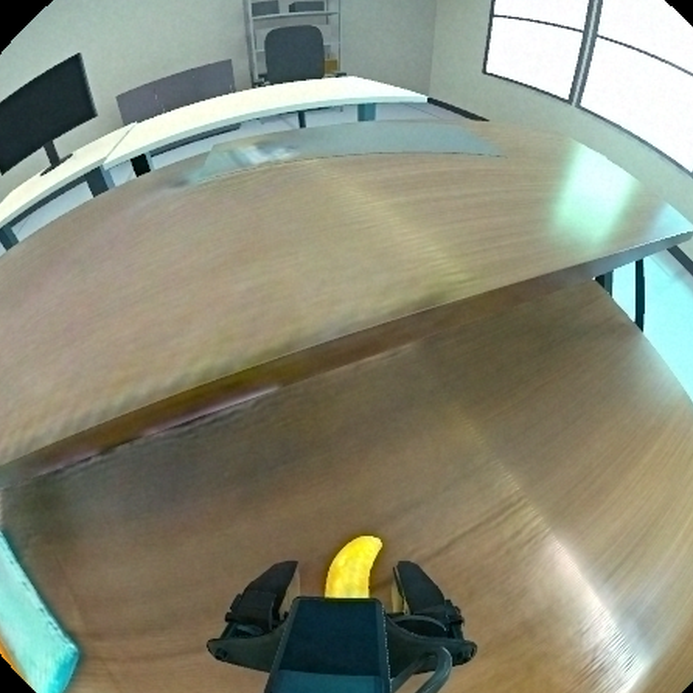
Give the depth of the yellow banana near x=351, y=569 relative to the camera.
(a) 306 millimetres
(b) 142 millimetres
b
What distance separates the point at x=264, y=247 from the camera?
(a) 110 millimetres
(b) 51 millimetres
a
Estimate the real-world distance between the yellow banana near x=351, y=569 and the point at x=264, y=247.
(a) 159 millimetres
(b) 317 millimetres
a
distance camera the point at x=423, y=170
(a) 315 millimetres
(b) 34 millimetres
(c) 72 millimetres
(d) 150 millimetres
d
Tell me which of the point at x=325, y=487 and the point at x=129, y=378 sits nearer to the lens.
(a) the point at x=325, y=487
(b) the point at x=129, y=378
b
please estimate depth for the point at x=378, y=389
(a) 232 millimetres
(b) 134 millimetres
a
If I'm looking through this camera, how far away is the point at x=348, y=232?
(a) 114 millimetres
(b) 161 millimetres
a
